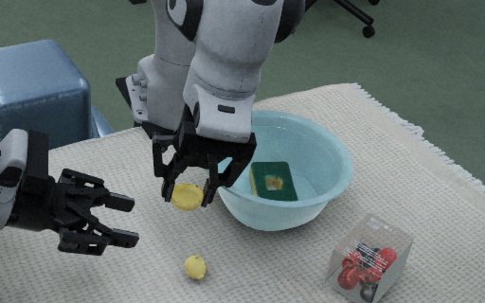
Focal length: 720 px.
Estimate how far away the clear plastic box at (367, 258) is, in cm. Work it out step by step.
Physical size ≈ 13.1 cm
Edge pixels: (344, 295), (391, 224)
Apparent size = √((391 − 344)² + (295 − 224)²) = 85 px
Distance = focal length × physical size ÷ apparent size = 720 × 13.1 ÷ 85 = 111.0 cm
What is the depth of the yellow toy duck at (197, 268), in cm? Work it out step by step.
Physical size ≈ 3.4 cm
Edge pixels: (186, 260), (204, 274)
Apparent size = √((204 − 186)² + (274 − 260)²) = 23 px
Distance = focal length × physical size ÷ apparent size = 720 × 3.4 ÷ 23 = 106.4 cm
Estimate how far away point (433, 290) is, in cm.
112.2
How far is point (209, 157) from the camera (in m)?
0.95
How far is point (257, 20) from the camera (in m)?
0.80
